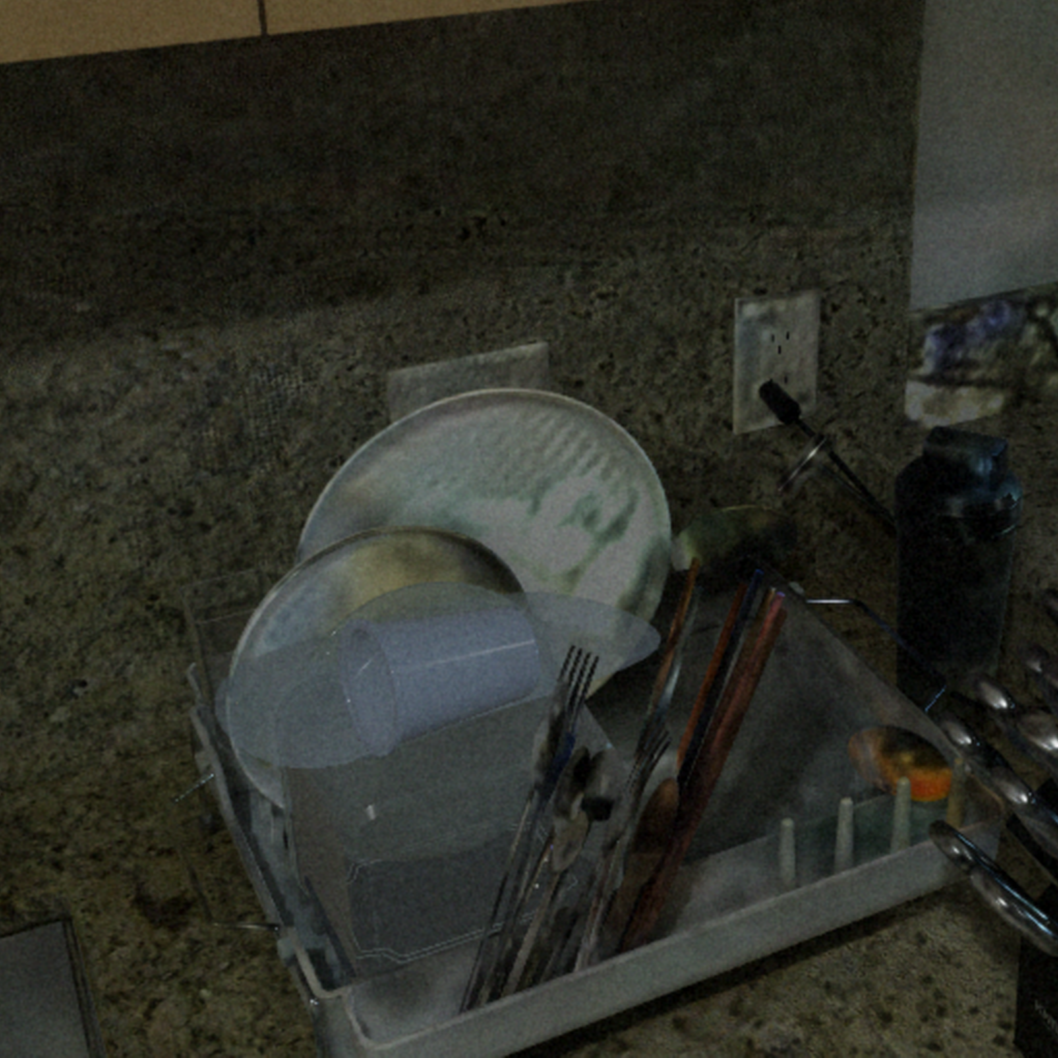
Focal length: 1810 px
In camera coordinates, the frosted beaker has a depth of 99 centimetres.
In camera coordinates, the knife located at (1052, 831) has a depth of 89 centimetres.
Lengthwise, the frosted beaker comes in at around 11 centimetres.
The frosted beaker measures 6 centimetres across.
